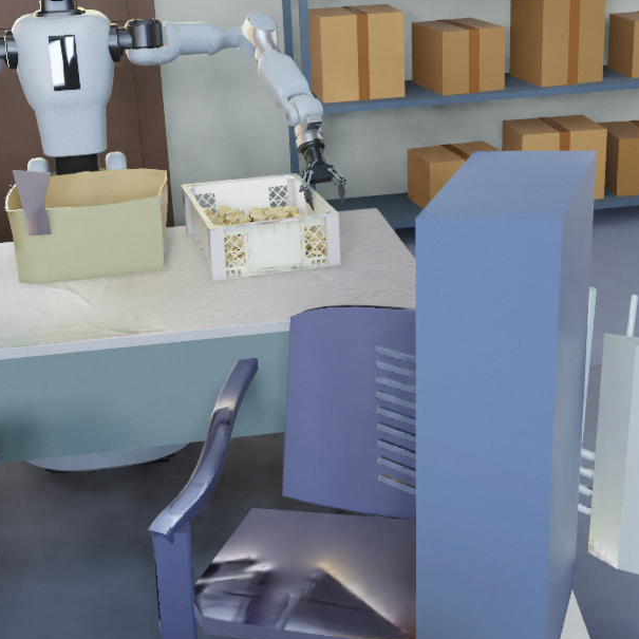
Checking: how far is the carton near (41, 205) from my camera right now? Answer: 2.9m
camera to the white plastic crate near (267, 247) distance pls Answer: 2.9m
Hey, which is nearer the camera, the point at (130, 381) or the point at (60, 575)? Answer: the point at (130, 381)
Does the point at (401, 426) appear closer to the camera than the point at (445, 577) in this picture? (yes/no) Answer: no
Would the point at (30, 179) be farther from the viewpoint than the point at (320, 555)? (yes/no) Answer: yes
